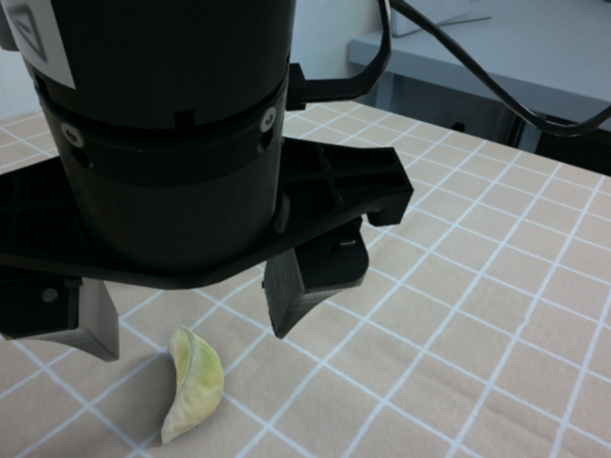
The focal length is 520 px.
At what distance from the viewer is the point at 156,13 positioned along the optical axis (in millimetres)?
79

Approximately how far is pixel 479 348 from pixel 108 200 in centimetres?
25.2

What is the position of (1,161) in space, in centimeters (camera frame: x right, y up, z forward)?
(-27.6, 6.1, 46.5)

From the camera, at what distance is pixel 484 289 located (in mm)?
354

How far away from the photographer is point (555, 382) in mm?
289

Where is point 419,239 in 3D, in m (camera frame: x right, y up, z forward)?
(0.087, -0.008, 0.398)

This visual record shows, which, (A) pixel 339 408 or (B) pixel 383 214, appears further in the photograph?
(A) pixel 339 408

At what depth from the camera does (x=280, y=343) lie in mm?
297

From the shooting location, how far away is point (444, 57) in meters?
0.909

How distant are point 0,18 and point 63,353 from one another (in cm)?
18.9

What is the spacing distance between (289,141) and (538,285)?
0.260m

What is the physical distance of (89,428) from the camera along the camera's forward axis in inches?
9.83

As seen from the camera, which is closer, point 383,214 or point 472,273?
point 383,214

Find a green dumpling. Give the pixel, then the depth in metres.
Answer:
(203, 400), 0.250 metres

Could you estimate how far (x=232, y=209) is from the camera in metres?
0.126

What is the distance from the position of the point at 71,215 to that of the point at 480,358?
240 mm

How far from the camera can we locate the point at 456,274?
1.200 ft

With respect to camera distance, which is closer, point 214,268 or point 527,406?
point 214,268
